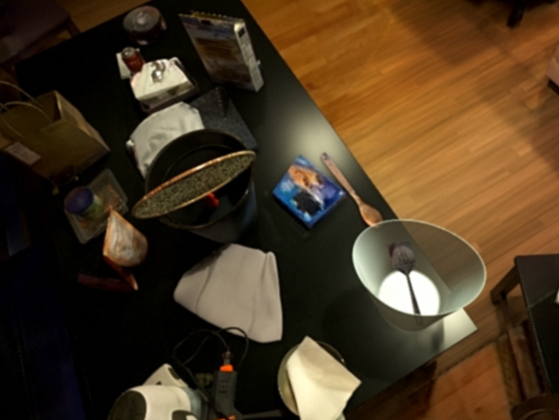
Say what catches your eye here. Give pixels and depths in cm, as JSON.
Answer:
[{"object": "white napkin", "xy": [310, 374], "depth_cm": 108.1}, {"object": "tall cardboard package", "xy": [218, 54], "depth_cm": 141.5}, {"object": "brown paper bag", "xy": [48, 140], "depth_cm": 134.1}, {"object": "light gray cloth", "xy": [252, 274], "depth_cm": 123.0}]

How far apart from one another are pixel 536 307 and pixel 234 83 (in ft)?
4.096

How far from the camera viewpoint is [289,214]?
1312mm

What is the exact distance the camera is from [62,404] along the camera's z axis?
1.554m

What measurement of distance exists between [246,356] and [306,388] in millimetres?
187

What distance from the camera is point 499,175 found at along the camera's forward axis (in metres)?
2.000

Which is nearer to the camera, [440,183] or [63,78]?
[63,78]

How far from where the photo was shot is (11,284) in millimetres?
1796

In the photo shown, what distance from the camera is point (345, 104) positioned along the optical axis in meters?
2.345

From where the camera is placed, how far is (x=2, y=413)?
1.585 metres

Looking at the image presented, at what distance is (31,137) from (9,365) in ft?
2.806

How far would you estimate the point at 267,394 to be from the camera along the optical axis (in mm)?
1129

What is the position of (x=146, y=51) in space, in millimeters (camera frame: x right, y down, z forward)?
(-529, -636, 1730)

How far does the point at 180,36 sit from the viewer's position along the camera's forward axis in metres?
1.728

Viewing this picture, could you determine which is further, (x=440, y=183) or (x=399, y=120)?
(x=399, y=120)

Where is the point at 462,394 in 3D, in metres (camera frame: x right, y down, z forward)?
(0.709, 0.705, 1.691)

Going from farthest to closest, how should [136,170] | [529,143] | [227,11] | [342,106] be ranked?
[342,106] → [529,143] → [227,11] → [136,170]

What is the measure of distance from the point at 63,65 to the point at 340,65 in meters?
1.429
